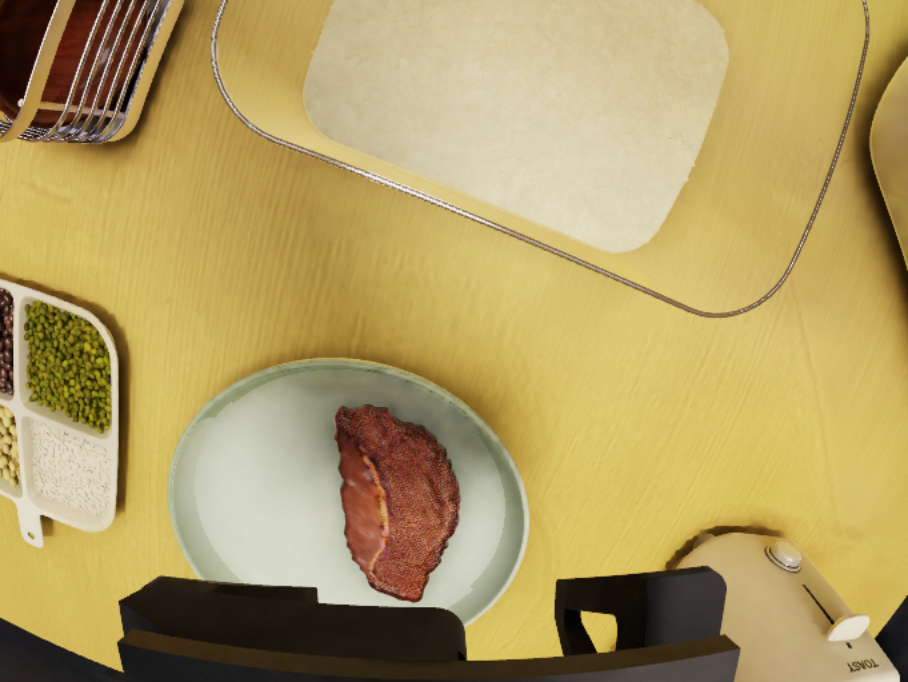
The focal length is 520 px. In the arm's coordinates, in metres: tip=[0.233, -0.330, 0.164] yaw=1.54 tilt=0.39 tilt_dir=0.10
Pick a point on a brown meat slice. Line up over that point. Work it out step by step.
Brown meat slice: pixel (418, 477)
Going straight down, the gripper lands at: (428, 445)
Gap right in the picture: about -0.005 m
Gap up in the picture: about -0.020 m
Picture right, in the arm's axes = (cos(yaw), sin(yaw)) = (cos(1.54), sin(1.54)) = (0.031, 1.000)
Picture up, in the arm's axes = (-sin(yaw), cos(yaw)) = (-1.000, 0.031)
Move = gap right * picture right + gap up * picture up = -0.005 * (0.031, 1.000) + (-0.020) * (-1.000, 0.031) = (0.020, -0.006) m
Goal = tip + move = (0.233, -0.330) + (0.020, -0.006) = (0.253, -0.336) m
Distance to move = sqrt(0.020^2 + (-0.006)^2) = 0.021 m
Lined up to begin with (within 0.02 m)? 0.021 >= 0.02, so no
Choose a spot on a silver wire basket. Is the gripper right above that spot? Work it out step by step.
Silver wire basket: pixel (119, 126)
Going straight down, the gripper lands at: (428, 445)
Gap right in the picture: about -0.151 m
Gap up in the picture: about 0.175 m
Picture right, in the arm's axes = (cos(yaw), sin(yaw)) = (cos(1.54), sin(1.54)) = (0.031, 1.000)
Picture up, in the arm's axes = (-sin(yaw), cos(yaw)) = (-1.000, 0.031)
Move = gap right * picture right + gap up * picture up = -0.151 * (0.031, 1.000) + 0.175 * (-1.000, 0.031) = (-0.180, -0.146) m
Goal = tip + move = (0.233, -0.330) + (-0.180, -0.146) = (0.053, -0.476) m
Distance to move = sqrt((-0.180)^2 + (-0.146)^2) = 0.232 m
Lined up (within 0.02 m)? 0.232 >= 0.02, so no
